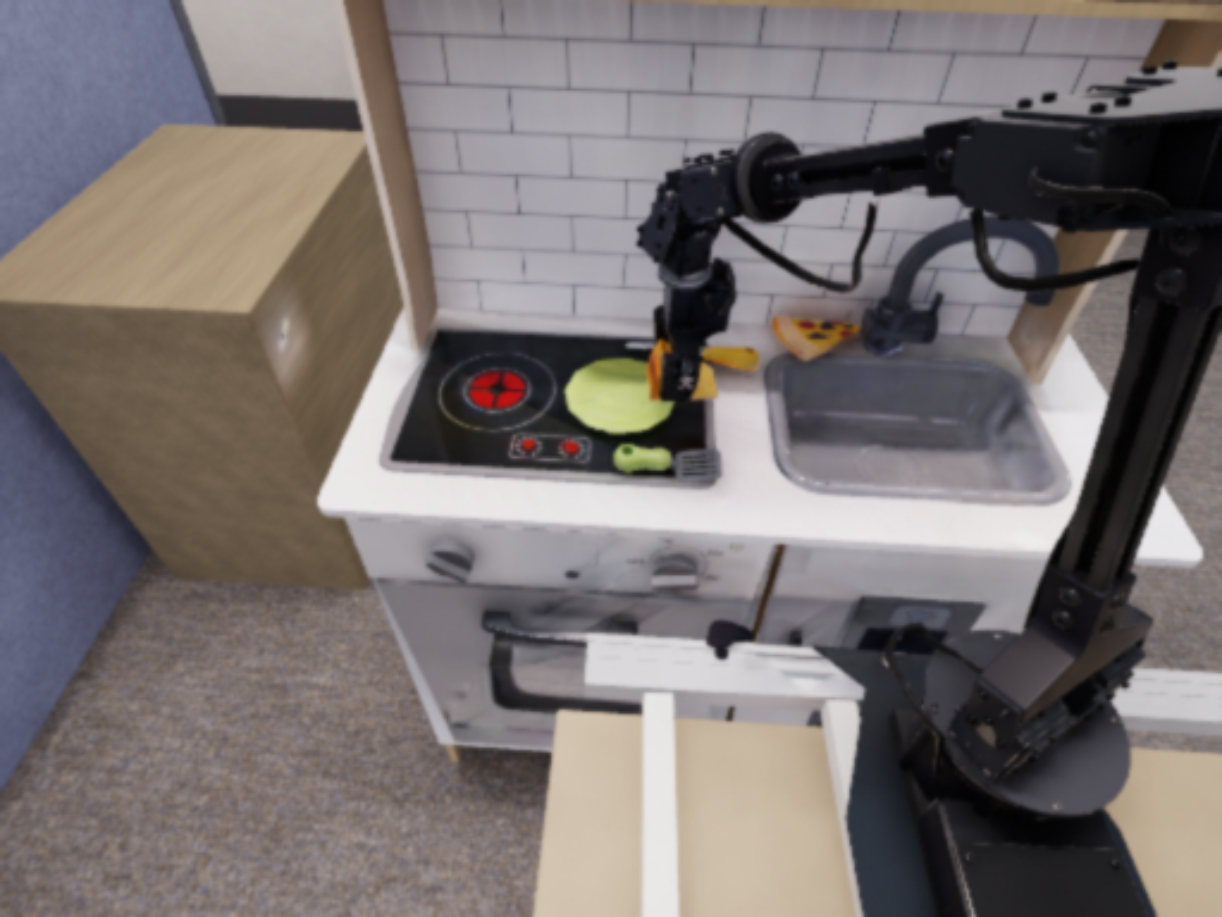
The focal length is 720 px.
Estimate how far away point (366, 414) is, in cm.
63.9
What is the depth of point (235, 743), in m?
0.994
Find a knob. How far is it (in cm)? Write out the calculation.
Position in the image: (452, 557)
Endpoints: (427, 549), (472, 566)
Apparent span = sqrt((472 - 427)^2 + (566 - 549)^2) = 48 px
True span: about 3.9 cm
Depth = focal length * true span / apparent span = 720 * 3.9 / 48 = 58.5 cm
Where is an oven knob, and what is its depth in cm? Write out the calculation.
Position in the image: (664, 567)
Endpoints: (652, 571), (699, 571)
Apparent span = 699 - 652 = 47 px
True span: about 3.8 cm
Depth = focal length * true span / apparent span = 720 * 3.8 / 47 = 58.2 cm
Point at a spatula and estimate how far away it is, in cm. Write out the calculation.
Position in the image: (655, 457)
Endpoints: (613, 460), (722, 467)
Apparent span = sqrt((722 - 613)^2 + (467 - 460)^2) = 109 px
True span: about 8.9 cm
Depth = focal length * true span / apparent span = 720 * 8.9 / 109 = 58.8 cm
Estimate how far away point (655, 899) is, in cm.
39.5
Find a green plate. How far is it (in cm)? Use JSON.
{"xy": [614, 388], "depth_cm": 65.6}
